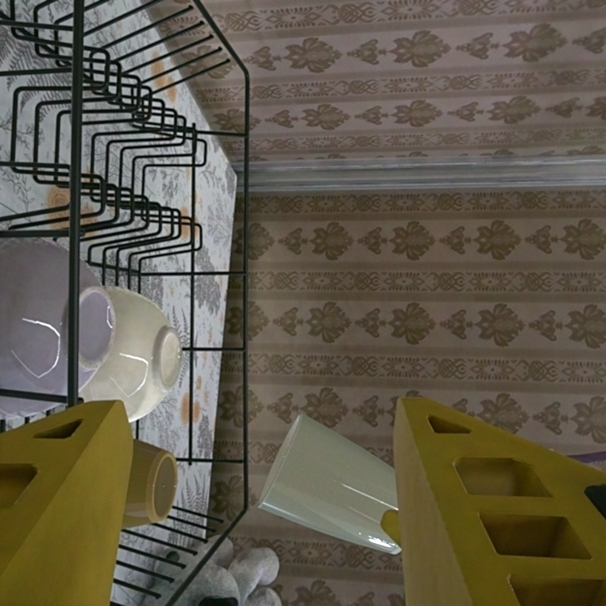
When the black wire dish rack near (73, 367) and the spot at pixel (424, 120) are compared by camera distance, the farther is the spot at pixel (424, 120).
Of the spot at pixel (96, 251) and the tall pale green cup near (352, 492), the camera is closer to the tall pale green cup near (352, 492).
From the viewpoint of this photo, the spot at pixel (136, 299) is 0.481 m away.
Checking the spot at pixel (370, 18) against the spot at pixel (520, 353), the farther from the camera turns out to be the spot at pixel (520, 353).
